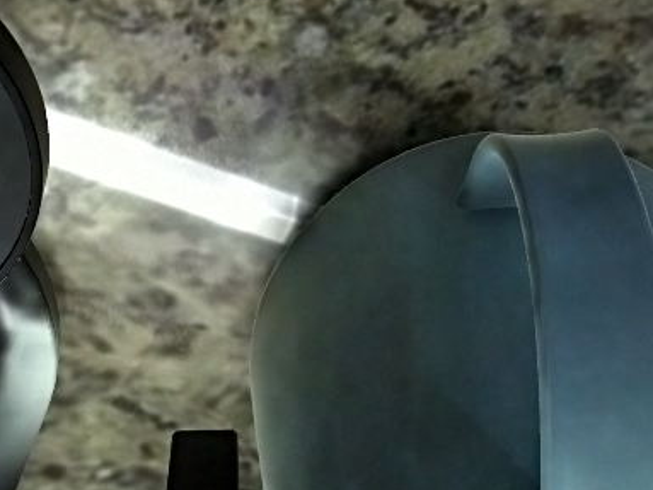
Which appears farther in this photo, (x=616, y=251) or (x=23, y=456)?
(x=23, y=456)

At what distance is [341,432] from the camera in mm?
323

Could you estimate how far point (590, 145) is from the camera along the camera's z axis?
0.291m

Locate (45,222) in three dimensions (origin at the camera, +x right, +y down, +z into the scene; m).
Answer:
(-0.074, -0.006, 0.383)

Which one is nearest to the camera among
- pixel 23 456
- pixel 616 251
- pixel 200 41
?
pixel 616 251

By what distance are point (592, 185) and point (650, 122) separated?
0.341ft

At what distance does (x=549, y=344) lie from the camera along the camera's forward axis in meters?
0.255

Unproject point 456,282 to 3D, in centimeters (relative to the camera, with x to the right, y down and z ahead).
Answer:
(2.9, 0.8, 32.9)

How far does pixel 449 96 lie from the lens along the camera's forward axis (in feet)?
1.202

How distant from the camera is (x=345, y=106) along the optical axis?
367 millimetres

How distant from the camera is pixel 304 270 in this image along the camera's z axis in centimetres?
36.7

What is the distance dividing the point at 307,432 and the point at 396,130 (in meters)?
0.083

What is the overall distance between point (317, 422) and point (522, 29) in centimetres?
10.7

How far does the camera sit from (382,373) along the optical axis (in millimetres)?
322

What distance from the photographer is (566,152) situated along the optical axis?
28.8 centimetres

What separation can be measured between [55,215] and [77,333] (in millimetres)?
40

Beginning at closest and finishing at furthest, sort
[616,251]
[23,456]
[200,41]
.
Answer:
1. [616,251]
2. [200,41]
3. [23,456]

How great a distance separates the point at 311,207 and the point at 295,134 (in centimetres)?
2.3

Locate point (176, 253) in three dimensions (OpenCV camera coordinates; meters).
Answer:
(-0.040, 0.002, 0.391)

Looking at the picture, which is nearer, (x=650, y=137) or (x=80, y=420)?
(x=650, y=137)

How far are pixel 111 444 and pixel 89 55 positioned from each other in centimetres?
12.9

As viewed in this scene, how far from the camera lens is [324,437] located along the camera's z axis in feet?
1.074
